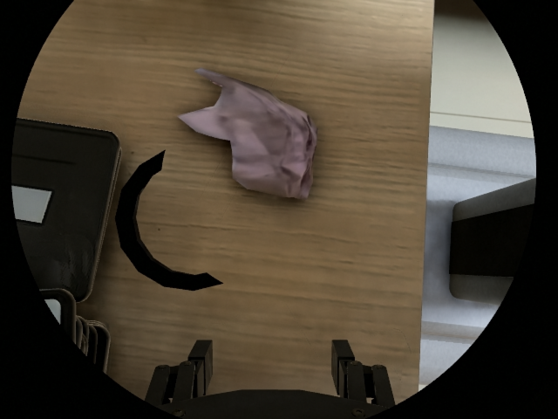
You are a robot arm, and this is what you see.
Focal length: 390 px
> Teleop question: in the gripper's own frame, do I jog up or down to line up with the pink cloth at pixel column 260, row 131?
Up
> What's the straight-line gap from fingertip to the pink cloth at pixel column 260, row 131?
~0.134 m
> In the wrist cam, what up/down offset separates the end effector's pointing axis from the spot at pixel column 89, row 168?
0.097 m up
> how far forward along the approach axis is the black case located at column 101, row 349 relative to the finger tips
~0.006 m
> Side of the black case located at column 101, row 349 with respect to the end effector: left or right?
Left
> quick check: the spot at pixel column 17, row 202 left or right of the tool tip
Left
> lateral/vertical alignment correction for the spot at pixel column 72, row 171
0.120 m left, 0.095 m up
